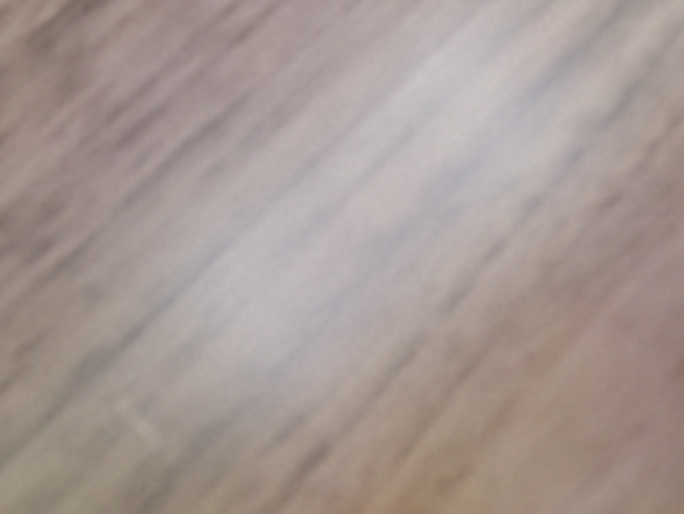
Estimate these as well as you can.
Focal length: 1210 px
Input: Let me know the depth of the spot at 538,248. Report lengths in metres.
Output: About 0.134 m.
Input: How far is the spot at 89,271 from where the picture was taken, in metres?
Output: Maybe 0.131 m.
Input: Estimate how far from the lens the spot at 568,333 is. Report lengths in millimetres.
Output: Somewhere near 133 mm.
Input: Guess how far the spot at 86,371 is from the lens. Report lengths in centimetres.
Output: Maybe 12.9 cm.
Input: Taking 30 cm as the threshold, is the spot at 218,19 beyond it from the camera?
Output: No
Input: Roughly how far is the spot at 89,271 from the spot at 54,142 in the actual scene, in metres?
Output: Looks like 0.015 m.
